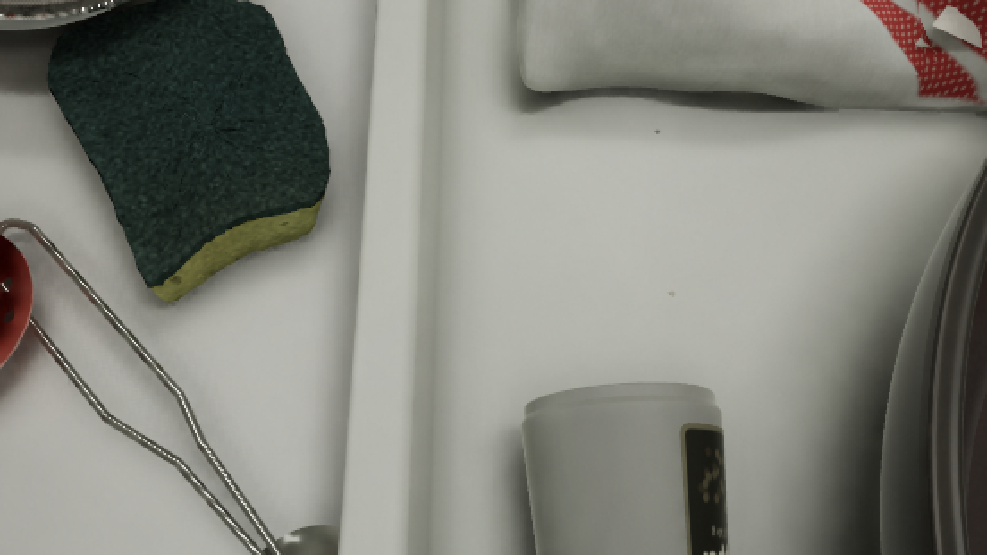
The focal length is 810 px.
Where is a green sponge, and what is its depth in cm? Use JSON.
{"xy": [208, 151], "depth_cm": 19.2}
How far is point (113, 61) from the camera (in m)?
0.197
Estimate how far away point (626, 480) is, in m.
0.151
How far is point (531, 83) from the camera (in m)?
0.210
